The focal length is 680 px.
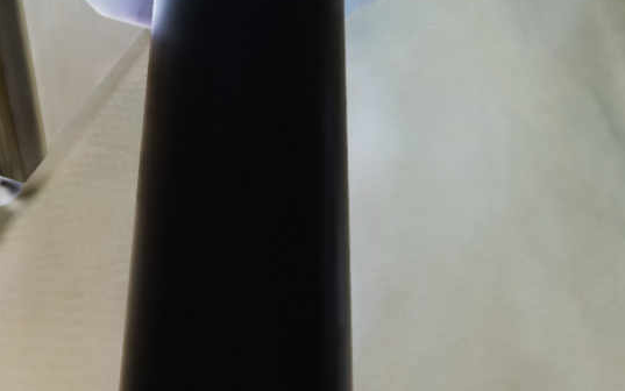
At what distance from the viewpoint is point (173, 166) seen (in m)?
0.095

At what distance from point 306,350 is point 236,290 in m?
0.012

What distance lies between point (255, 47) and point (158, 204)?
0.026 metres

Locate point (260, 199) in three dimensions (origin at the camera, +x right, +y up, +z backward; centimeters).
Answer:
(-0.7, -0.1, -9.1)

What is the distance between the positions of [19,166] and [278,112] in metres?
0.111

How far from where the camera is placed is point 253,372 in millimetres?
85

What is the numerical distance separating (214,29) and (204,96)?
1.1cm

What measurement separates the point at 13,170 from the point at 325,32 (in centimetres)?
11.3

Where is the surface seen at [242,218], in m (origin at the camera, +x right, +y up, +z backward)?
(-0.009, -0.003, -0.090)

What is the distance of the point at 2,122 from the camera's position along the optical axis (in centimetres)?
17.0

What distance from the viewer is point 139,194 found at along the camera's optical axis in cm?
10.0

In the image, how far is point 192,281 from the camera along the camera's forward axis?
0.290 feet

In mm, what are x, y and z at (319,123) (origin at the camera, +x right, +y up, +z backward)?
(1, 11, -99)

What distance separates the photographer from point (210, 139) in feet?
0.307

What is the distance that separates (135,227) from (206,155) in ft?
0.054

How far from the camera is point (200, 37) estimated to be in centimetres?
9.9

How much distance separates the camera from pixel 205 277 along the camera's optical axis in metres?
0.088

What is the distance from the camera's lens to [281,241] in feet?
0.298
